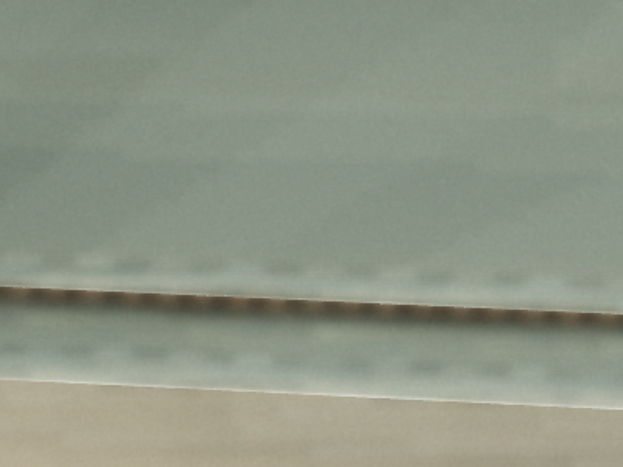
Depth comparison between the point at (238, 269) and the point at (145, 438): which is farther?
point at (145, 438)
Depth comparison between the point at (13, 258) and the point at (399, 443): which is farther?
point at (399, 443)
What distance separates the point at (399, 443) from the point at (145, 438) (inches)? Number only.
1.3
